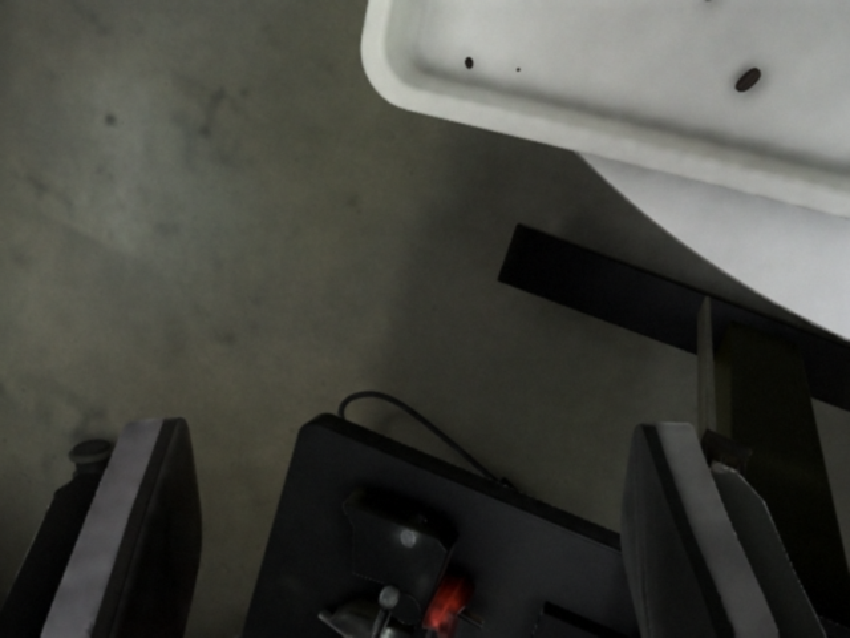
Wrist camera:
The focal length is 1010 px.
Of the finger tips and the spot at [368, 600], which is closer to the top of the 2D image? the finger tips
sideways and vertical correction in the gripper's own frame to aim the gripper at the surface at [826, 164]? right 192 millimeters, down 105 millimeters
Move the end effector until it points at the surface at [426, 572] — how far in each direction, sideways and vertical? right 3 millimeters, down 262 millimeters
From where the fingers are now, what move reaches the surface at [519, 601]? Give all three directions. right 47 millimeters, down 284 millimeters, forward 238 millimeters
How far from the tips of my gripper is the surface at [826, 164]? 408 millimeters
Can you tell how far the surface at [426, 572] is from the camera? 468 millimeters
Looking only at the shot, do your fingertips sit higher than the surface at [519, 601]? yes
